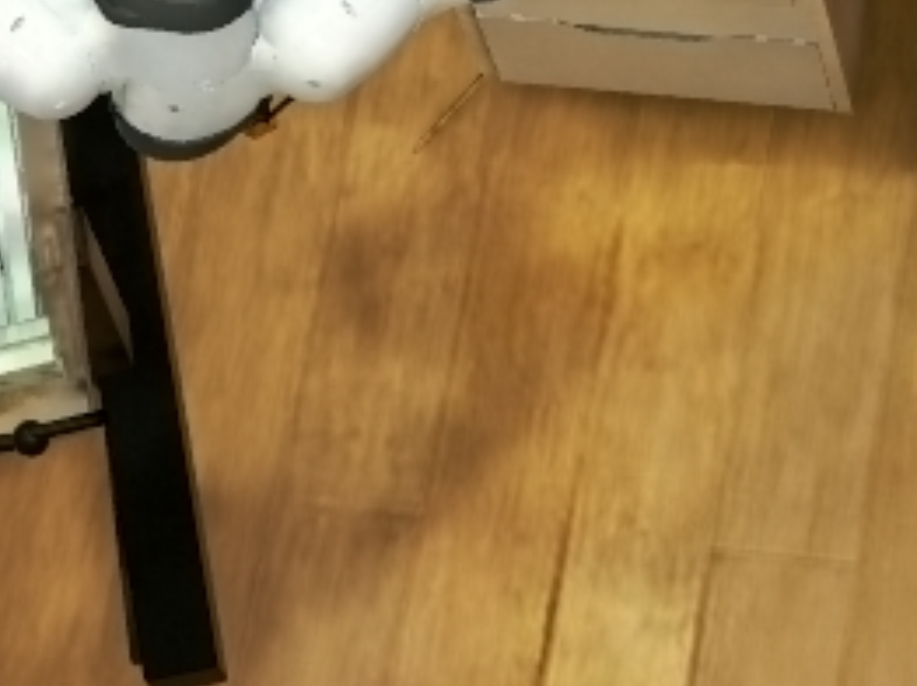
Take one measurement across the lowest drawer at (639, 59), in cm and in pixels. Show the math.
Actual size ≈ 32.1 cm
Endpoints: (490, 46), (825, 76)
Size in pixels = sqrt((825 - 490)^2 + (76 - 46)^2) = 336 px
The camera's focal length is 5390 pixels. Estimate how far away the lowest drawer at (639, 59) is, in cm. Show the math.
Distance from the camera = focal length * actual size / size in pixels = 5390 * 32.1 / 336 = 514.9 cm
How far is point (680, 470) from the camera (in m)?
5.042
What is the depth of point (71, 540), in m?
5.097
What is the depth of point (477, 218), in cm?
517.1
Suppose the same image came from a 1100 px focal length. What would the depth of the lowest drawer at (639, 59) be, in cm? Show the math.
Distance from the camera = focal length * actual size / size in pixels = 1100 * 32.1 / 336 = 105.1 cm
